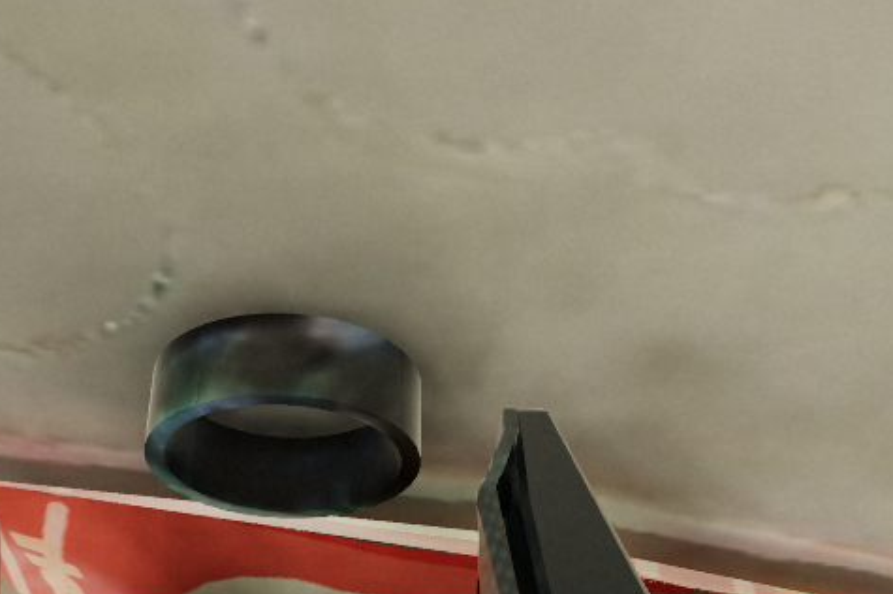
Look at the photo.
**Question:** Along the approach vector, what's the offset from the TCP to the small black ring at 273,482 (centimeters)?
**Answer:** about 0.9 cm

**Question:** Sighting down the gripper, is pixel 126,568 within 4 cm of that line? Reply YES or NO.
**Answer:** YES

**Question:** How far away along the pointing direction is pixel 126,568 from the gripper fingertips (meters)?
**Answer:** about 0.008 m

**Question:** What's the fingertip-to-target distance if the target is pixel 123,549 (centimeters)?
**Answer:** about 2.5 cm

